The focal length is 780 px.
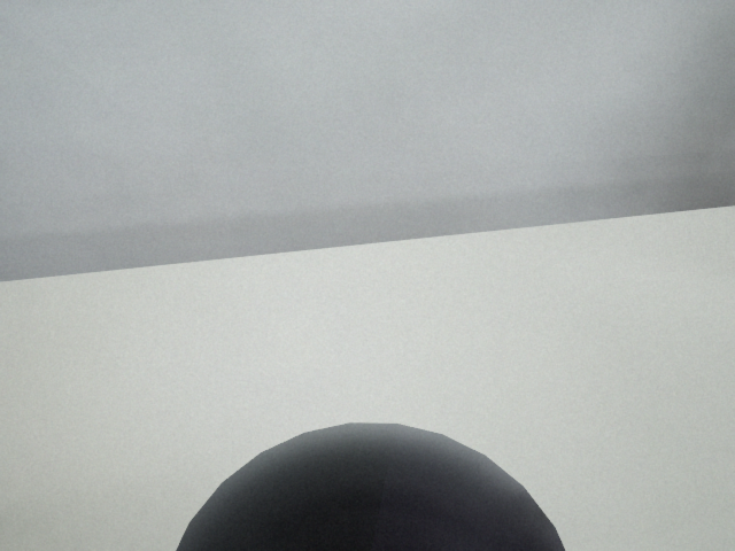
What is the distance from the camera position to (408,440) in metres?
0.08

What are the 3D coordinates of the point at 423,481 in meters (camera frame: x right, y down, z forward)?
(0.005, 0.019, 0.070)

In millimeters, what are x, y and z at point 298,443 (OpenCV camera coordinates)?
(-7, 16, 76)

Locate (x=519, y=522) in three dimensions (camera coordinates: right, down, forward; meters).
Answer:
(0.014, 0.022, 0.069)

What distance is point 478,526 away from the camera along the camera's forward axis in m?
0.07

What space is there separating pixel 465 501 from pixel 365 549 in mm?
12

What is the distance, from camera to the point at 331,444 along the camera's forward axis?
0.07m

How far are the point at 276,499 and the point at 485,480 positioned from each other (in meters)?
0.02

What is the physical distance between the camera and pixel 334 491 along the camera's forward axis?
68mm

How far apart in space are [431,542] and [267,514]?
1.5 centimetres

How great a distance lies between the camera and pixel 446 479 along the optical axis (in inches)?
2.80

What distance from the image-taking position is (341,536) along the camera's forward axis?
0.207 feet

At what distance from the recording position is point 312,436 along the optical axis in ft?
0.25

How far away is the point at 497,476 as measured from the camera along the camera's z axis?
73 millimetres

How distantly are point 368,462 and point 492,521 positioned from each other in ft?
0.04

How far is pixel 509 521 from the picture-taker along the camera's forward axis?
0.226ft
